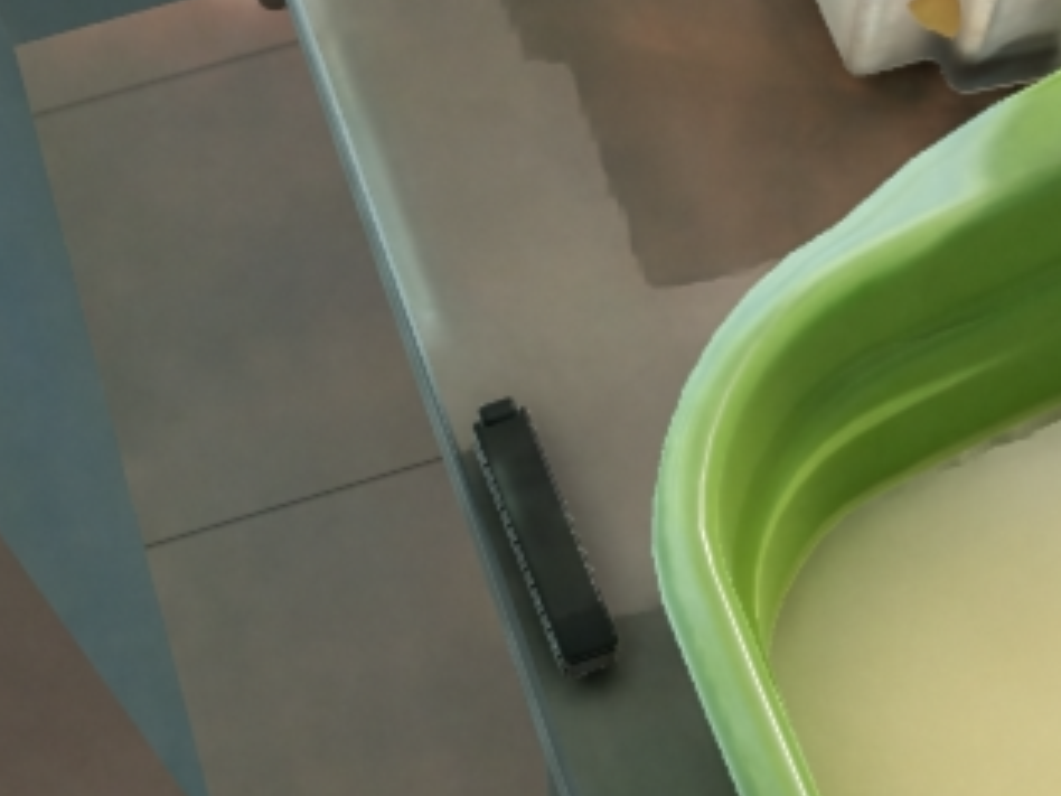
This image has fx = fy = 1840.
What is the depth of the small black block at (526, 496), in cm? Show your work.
Physical span ~ 8.9 cm
Edge pixels: (489, 403), (595, 668)
Span in the image = sqrt((595 - 489)**2 + (668 - 403)**2) = 285 px
Depth = focal length * physical span / span in the image = 1840 * 8.9 / 285 = 57.5 cm
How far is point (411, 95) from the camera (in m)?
0.637
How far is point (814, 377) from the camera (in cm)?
45.6
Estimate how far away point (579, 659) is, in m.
0.538
